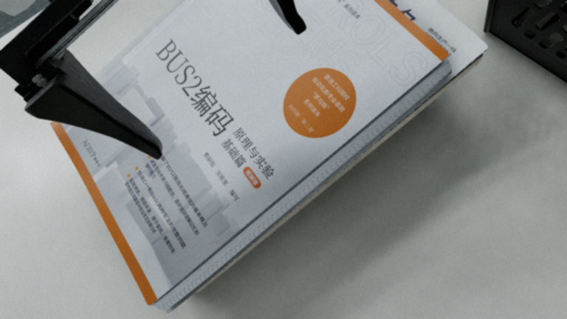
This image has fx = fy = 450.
camera to the surface at (204, 257) distance pls
It's about 11.9 inches away.

What's the camera depth reading for the white book at (442, 31)?
Estimated at 12.1 inches.

How far is the white book at (442, 31) from the black book stand at (497, 16)?
Estimated: 2.3 inches.

How much farther than the surface at (52, 1) is the black book stand at (497, 16) from the camera?
It's 5.3 inches farther away.

ok so the surface at (70, 298) and the surface at (132, 95), which one is further away from the camera in this shot
The surface at (70, 298) is farther.

